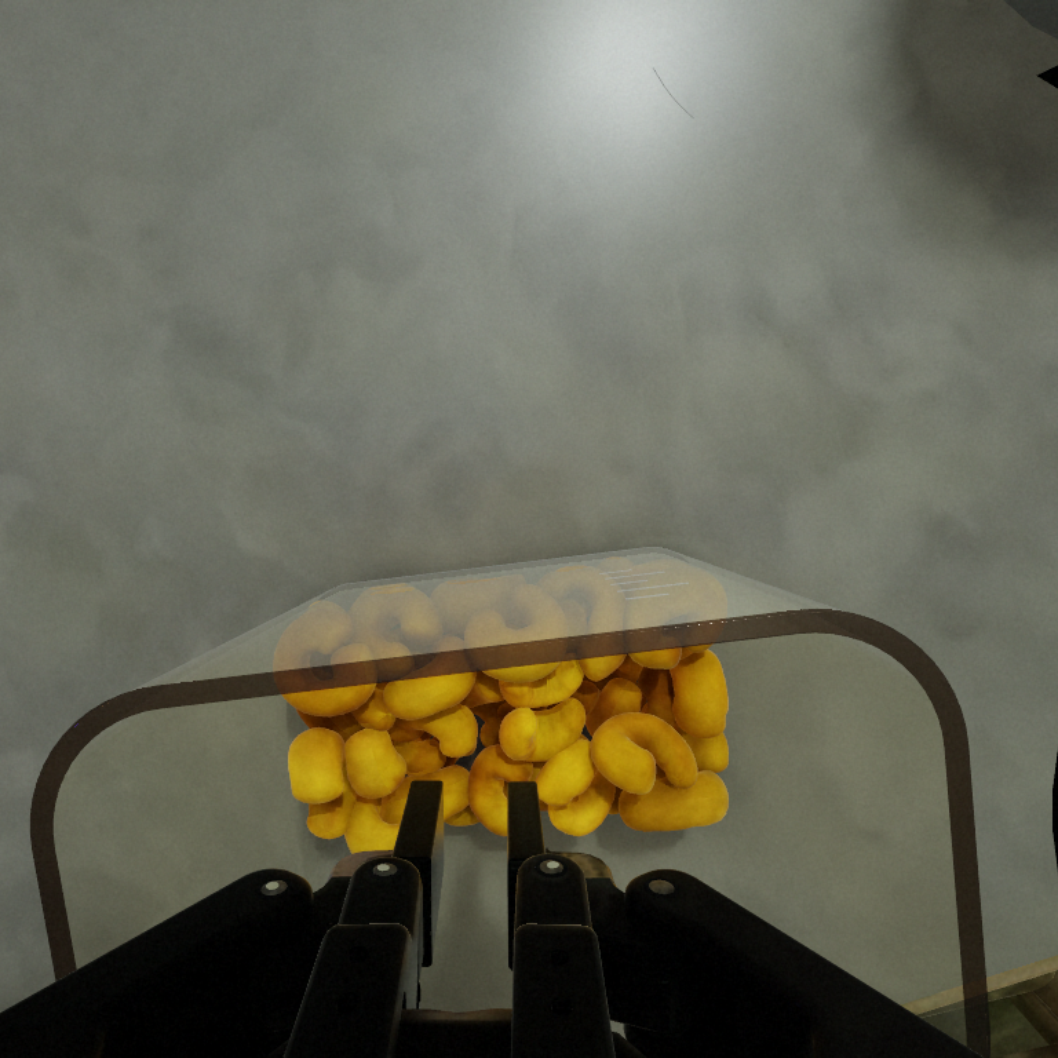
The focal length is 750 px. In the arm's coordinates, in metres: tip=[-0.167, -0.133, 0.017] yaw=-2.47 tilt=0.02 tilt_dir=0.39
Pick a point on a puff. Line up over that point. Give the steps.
Puff: at (547, 732)
Where the gripper would land: (488, 708)
Offset right in the image ≈ 0.020 m
Offset up in the image ≈ -0.003 m
Image right, in the arm's axes = (cos(yaw), sin(yaw)) = (cos(-2.47), sin(-2.47)) = (-0.783, -0.622)
Image up, in the arm's axes = (-sin(yaw), cos(yaw)) = (0.622, -0.783)
Move = offset right × image right + offset up × image up = 0.020 × (-0.783, -0.622) + (-0.003) × (0.622, -0.783) = (-0.018, -0.010) m
Target = tip + move = (-0.167, -0.133) + (-0.018, -0.010) = (-0.185, -0.143) m
Length of the move = √((-0.018)² + (-0.010)²) = 0.021 m
Lined up before moving (within 0.02 m)? 0.021 ≥ 0.02, so no
